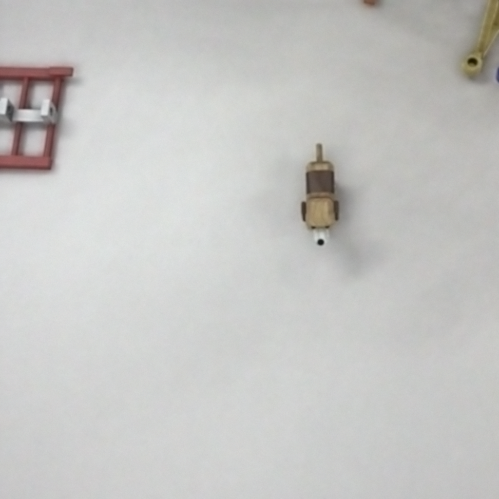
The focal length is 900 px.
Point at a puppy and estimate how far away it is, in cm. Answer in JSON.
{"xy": [318, 206], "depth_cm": 61.0}
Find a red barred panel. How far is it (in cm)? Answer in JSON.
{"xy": [9, 112], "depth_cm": 69.8}
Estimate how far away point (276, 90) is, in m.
0.70
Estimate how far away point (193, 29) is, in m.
0.72
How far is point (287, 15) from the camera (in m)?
0.72
